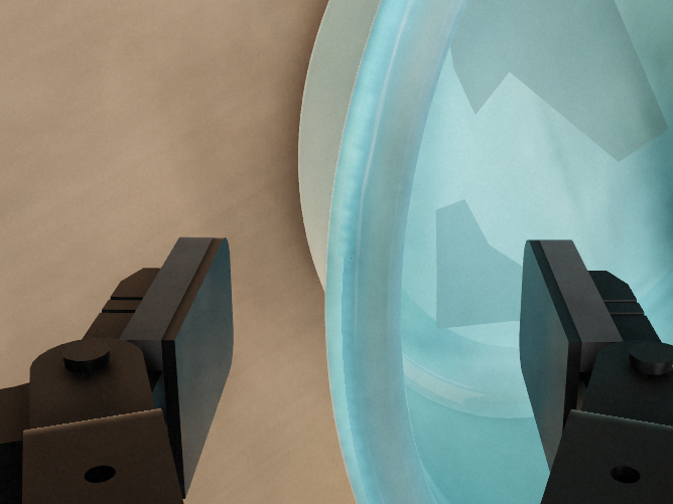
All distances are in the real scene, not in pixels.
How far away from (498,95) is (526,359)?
0.400ft

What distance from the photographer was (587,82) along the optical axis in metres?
0.273

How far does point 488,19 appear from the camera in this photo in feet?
0.825

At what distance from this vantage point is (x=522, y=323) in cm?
15.8

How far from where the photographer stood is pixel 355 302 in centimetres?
15.4

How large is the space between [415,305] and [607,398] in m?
0.164

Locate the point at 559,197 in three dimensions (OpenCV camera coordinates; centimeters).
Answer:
(6.3, -1.5, 28.2)

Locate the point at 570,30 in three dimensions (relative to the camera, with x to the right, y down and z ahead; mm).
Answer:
(62, -59, 265)

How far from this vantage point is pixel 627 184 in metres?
0.292

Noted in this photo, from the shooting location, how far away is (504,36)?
0.838 feet

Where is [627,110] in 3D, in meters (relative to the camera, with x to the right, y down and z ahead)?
(0.083, -0.040, 0.283)

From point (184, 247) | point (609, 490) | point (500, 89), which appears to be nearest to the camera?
point (609, 490)

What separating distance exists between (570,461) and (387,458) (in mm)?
82

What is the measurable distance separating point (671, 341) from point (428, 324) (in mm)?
91

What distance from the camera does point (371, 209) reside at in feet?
0.490

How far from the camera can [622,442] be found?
8.9 centimetres

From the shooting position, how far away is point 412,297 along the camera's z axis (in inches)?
10.56

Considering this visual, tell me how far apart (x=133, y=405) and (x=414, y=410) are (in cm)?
15.0

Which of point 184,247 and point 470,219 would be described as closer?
point 184,247

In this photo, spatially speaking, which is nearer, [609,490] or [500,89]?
[609,490]

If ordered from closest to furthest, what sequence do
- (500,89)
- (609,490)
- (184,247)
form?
(609,490) → (184,247) → (500,89)

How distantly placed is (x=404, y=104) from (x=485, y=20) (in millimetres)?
114

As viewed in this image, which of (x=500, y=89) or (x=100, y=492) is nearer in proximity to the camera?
(x=100, y=492)
